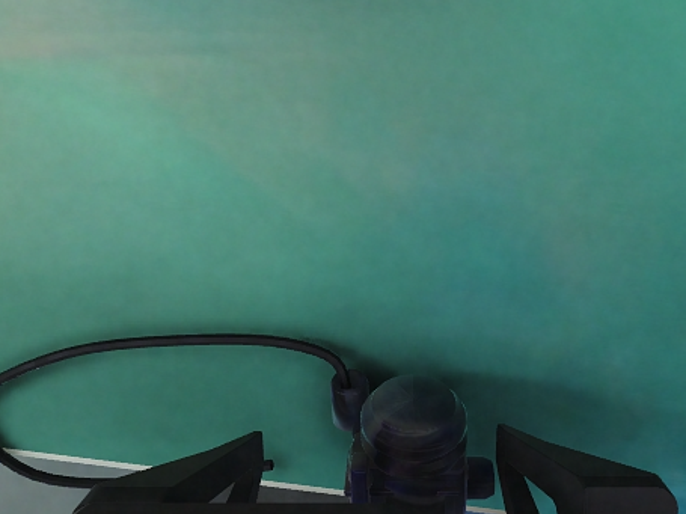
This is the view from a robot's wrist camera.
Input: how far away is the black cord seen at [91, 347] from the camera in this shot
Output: 210 mm
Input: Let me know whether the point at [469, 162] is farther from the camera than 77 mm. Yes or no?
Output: Yes
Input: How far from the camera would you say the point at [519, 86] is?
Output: 161 mm
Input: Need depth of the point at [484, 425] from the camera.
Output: 217 mm
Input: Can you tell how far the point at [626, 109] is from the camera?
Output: 160 mm
